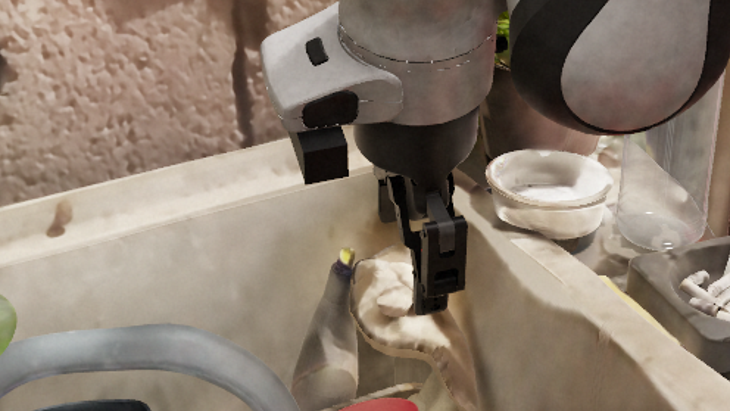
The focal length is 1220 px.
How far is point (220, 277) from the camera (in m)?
0.856
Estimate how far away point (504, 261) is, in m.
0.780
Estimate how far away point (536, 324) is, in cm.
75.8
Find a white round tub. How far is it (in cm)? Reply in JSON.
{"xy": [562, 196], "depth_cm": 81.0}
